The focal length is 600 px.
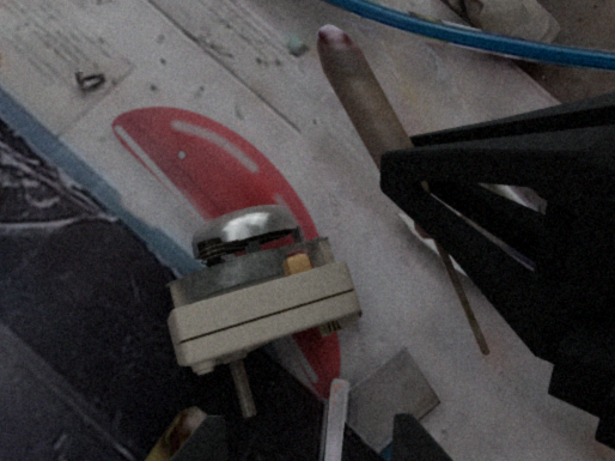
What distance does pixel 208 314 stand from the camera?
20.6 centimetres

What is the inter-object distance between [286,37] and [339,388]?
0.170 m

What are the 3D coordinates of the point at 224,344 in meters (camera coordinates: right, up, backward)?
(-0.028, -0.038, -0.205)

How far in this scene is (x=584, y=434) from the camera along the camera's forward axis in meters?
0.291

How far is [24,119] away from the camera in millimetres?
259

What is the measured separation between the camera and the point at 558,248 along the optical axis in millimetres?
164

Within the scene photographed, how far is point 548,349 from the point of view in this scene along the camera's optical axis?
0.170m

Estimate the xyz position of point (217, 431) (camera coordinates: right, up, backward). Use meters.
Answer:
(-0.014, -0.032, -0.097)

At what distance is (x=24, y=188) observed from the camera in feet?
0.829

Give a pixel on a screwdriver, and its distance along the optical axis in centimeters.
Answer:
(367, 93), 20.4 centimeters

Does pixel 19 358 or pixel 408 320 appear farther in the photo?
pixel 408 320

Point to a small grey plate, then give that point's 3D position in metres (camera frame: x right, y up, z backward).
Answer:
(372, 423), at (0.028, -0.083, -0.265)

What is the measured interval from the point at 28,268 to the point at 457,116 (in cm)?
21.7

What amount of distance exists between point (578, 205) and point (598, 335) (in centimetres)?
3.6

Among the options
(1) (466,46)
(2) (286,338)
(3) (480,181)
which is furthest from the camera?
(1) (466,46)

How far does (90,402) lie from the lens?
0.243 m

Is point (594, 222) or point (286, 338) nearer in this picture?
point (594, 222)

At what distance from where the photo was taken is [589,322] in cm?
16.1

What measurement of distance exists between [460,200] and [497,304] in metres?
0.043
